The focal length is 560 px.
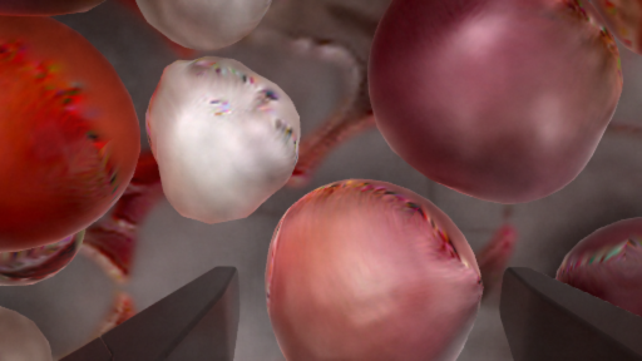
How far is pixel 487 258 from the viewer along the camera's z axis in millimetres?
133

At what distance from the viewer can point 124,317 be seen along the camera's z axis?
0.451 ft

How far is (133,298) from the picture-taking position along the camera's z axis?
0.135m

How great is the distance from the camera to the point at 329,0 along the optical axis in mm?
103

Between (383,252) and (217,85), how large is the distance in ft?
0.128

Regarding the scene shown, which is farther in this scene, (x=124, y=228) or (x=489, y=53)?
(x=124, y=228)

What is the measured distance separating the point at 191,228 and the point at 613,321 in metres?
0.085

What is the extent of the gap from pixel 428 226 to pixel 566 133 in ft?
0.090

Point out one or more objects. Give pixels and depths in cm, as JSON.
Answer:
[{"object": "onion", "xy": [352, 250], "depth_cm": 9.1}]

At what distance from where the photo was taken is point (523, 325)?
0.095 m

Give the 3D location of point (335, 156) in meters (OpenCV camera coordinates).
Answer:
(0.003, -0.005, 0.119)

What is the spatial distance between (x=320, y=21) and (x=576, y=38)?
0.046 meters

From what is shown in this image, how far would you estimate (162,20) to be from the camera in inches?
3.44

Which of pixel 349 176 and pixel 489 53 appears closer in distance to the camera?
pixel 489 53

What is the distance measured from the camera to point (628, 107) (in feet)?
0.376

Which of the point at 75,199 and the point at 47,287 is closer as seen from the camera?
the point at 75,199

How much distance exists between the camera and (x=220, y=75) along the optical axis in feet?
0.309

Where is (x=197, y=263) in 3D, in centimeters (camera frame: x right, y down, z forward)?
(-2.9, 1.9, 13.0)
